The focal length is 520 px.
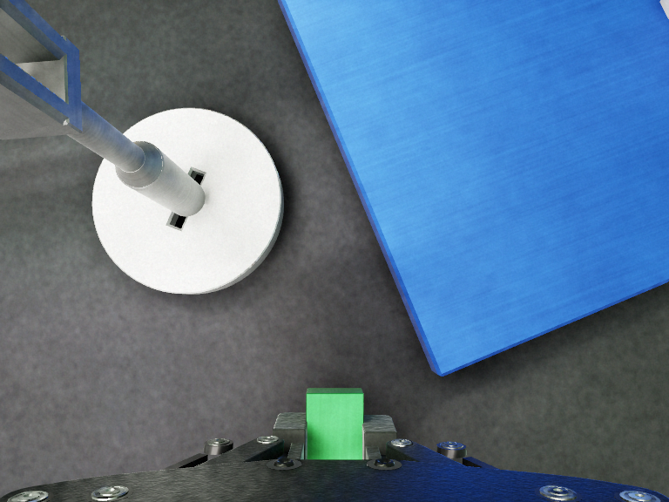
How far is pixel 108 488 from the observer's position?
0.069 meters

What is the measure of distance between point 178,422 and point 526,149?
0.132m

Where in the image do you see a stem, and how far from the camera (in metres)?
(48,55), 0.071 metres

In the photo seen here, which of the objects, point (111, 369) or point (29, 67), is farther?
point (111, 369)

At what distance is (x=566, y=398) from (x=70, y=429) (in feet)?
0.497

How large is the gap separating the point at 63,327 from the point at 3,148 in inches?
2.39

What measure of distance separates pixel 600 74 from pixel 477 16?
40 mm

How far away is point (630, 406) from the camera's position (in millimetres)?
158

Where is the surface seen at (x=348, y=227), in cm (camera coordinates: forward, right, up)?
(16.3, 0.4, 0.7)

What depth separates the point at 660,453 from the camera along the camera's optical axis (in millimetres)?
157

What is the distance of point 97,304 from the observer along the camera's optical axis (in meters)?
0.160

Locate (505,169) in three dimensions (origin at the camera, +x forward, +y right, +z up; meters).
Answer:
(0.151, 0.050, 0.024)

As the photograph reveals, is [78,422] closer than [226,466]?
No

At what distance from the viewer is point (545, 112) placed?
0.501 feet

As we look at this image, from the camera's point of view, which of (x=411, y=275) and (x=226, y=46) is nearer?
(x=411, y=275)

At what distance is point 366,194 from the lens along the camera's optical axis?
0.493 feet

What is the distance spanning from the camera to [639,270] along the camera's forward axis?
148 millimetres

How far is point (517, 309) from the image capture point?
0.483 ft
